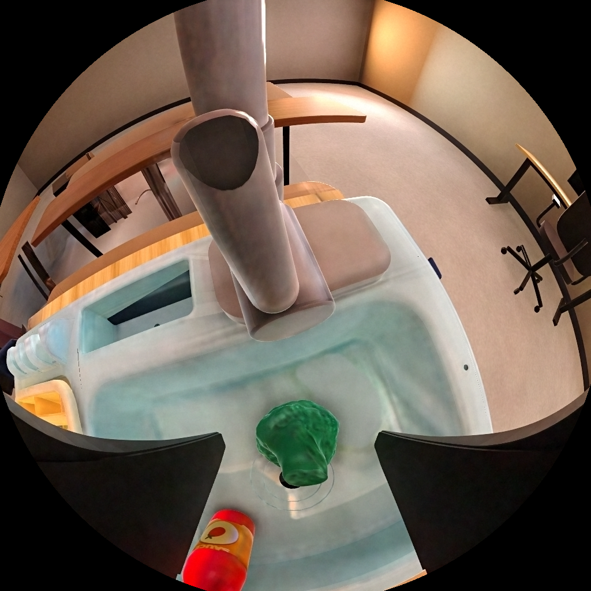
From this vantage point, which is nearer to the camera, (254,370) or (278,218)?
(278,218)

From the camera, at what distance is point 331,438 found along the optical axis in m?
0.10

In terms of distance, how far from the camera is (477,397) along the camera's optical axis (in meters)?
0.08

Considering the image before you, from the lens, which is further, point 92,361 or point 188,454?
point 92,361

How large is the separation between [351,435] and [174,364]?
12.1cm

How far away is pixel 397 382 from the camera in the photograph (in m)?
0.12

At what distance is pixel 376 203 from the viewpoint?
12.7 cm

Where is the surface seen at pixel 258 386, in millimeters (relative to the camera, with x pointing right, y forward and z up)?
(-25, 134, -62)

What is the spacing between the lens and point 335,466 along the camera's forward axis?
0.368 ft

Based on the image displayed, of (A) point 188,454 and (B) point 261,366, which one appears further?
(B) point 261,366

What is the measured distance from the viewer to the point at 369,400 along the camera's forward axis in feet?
0.43

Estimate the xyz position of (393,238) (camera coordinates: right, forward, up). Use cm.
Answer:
(5.9, 11.5, 3.4)

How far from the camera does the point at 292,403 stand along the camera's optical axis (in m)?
0.11

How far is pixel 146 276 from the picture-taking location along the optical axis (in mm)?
106

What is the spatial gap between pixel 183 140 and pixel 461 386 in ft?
0.45

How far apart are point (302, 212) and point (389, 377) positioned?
12.2 cm

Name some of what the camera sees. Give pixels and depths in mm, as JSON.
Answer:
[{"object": "grey faucet spout", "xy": [234, 148], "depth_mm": 18}, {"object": "red bottle", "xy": [225, 521], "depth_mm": 76}, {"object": "green toy broccoli", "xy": [304, 455], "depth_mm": 74}]

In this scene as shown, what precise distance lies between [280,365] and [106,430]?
0.13 m
